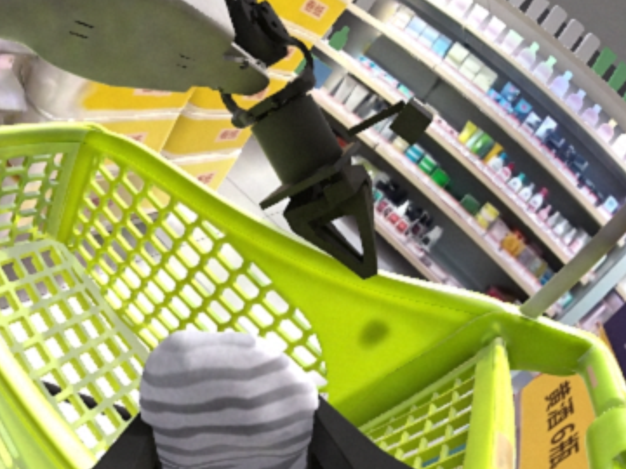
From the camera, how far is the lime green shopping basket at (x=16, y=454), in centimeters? Around 17.3 cm.
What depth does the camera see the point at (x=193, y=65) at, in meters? It's about 0.290 m away.
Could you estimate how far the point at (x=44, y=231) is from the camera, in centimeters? The point at (x=44, y=231) sits about 45.0 cm away.
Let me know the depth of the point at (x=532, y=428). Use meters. 0.616 m or so.
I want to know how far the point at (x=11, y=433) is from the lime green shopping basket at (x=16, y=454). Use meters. That's roughly 0.019 m.
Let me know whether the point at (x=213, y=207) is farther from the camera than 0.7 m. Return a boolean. false
